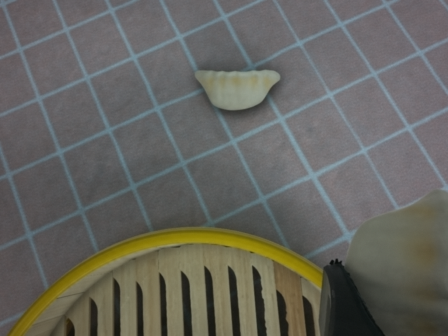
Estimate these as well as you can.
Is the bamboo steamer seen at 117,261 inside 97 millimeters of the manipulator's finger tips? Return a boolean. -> false
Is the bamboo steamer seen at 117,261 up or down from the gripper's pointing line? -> down
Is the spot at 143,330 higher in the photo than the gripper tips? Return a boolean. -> false
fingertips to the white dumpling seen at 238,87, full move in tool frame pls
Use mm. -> 43 millimeters to the left; 51 millimeters up; 151 millimeters forward
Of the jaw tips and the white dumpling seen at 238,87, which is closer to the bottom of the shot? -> the jaw tips
